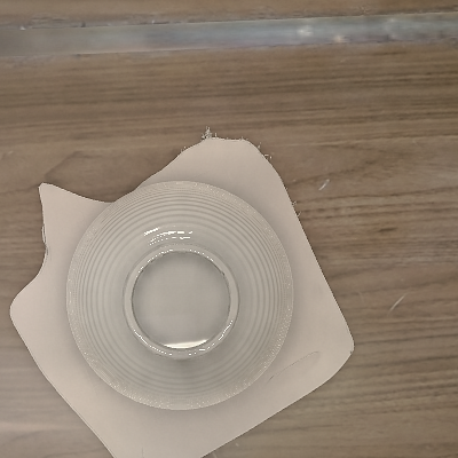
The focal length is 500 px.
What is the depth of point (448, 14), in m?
0.333
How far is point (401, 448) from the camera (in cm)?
31.2
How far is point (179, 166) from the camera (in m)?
0.318
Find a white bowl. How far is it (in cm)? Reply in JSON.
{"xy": [224, 291], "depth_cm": 25.1}
